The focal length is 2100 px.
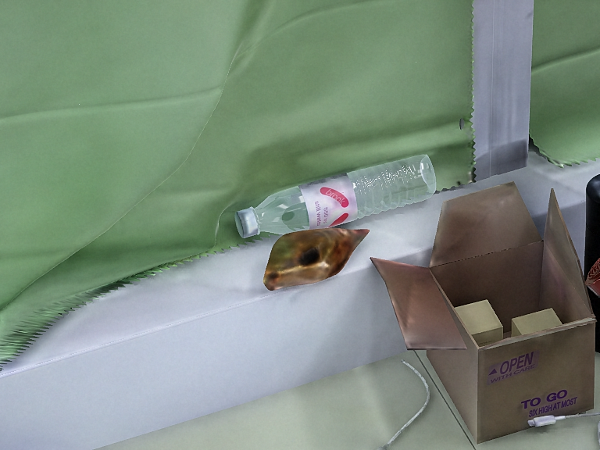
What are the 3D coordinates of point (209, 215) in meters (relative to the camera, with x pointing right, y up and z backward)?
(-0.098, 0.011, -2.288)

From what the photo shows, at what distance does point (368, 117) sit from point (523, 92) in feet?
0.628

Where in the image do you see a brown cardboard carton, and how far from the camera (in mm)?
[500,401], 2263 mm

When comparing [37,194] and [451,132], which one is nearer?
[37,194]

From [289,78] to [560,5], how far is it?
34.1cm

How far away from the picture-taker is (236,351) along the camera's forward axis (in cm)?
231.2

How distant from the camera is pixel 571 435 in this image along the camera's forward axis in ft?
7.525

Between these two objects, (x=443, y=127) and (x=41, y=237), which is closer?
(x=41, y=237)

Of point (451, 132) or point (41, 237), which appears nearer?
point (41, 237)

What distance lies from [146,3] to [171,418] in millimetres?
523

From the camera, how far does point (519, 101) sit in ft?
7.764

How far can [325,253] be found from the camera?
2284mm

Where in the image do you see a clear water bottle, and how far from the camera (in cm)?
(362, 191), 233.3 cm

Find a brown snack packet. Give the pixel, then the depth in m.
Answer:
[290,266], 2.278 m

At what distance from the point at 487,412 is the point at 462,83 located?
1.186 feet

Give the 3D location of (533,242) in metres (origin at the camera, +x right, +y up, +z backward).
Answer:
(0.263, -0.020, -2.355)

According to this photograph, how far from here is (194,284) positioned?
230.2 cm

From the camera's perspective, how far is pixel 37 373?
87.57 inches

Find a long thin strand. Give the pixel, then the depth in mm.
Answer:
[383,448], 2284 mm

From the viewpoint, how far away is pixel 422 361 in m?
2.397

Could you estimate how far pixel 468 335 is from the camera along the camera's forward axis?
2227 millimetres
